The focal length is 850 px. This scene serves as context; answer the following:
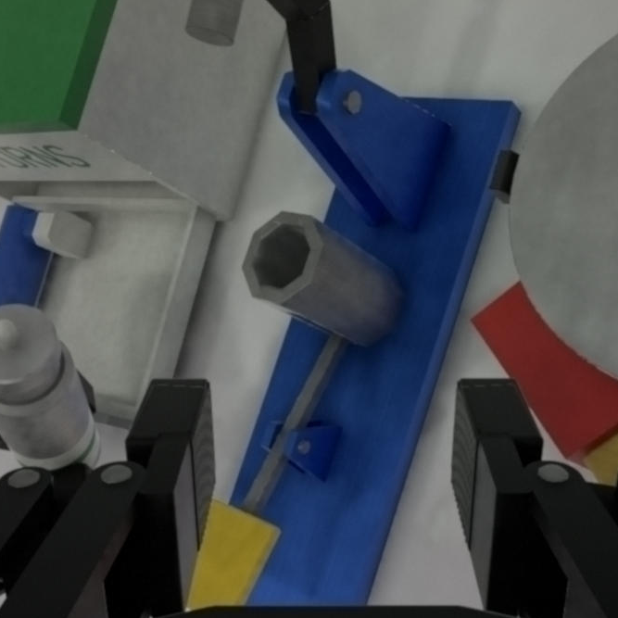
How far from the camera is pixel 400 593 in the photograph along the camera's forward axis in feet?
1.086

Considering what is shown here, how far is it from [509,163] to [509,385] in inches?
4.97

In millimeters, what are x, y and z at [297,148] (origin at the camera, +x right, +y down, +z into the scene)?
(-6, -81, 432)

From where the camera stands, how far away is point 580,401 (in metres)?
0.254

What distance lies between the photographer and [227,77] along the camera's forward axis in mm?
430

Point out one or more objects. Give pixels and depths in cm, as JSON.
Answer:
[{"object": "crusher", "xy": [347, 279], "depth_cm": 32.2}, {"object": "canister", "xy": [55, 407], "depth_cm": 19.2}]

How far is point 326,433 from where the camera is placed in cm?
34.6

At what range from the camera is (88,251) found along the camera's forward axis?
48.7cm

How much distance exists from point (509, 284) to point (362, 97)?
0.096 m

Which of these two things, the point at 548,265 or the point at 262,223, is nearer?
the point at 548,265

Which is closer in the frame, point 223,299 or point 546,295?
point 546,295

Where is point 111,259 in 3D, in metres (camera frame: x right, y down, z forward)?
(-0.109, -0.027, 0.475)

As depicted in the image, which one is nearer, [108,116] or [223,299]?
[108,116]

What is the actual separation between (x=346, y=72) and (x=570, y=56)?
112mm

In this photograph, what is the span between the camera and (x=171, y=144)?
404 mm

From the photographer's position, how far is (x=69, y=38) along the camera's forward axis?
366mm

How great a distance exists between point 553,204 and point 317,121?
0.437 feet

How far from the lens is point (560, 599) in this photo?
3.92 inches
